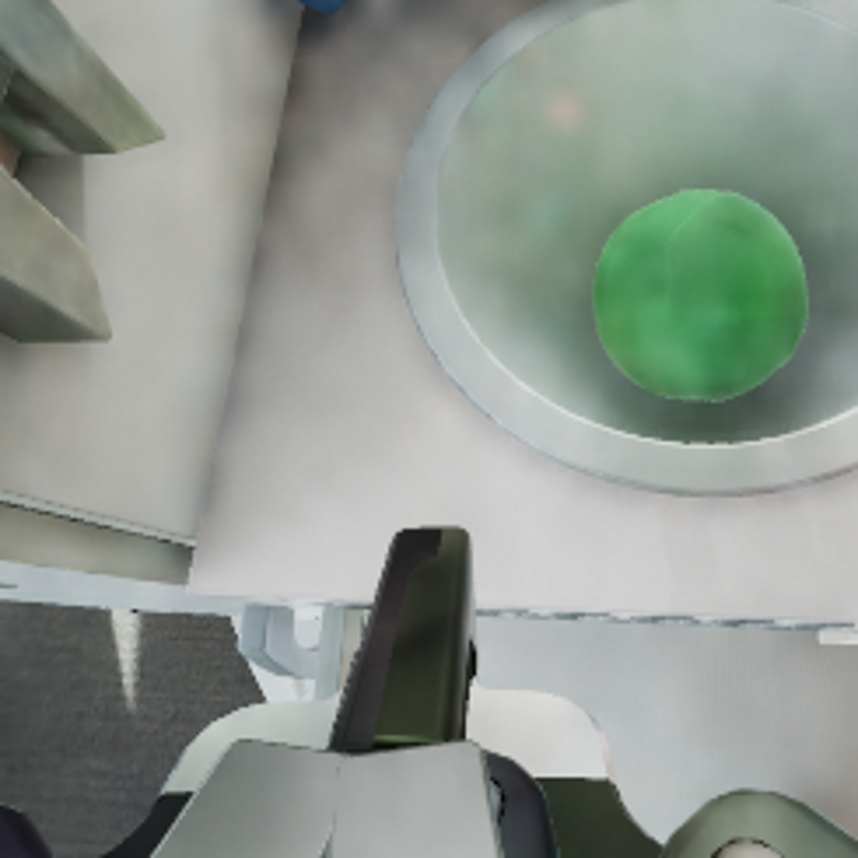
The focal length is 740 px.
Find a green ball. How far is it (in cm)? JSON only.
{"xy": [726, 299], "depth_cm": 19.7}
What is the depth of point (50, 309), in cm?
11.5
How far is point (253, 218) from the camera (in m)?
0.216
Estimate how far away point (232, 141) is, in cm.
20.4
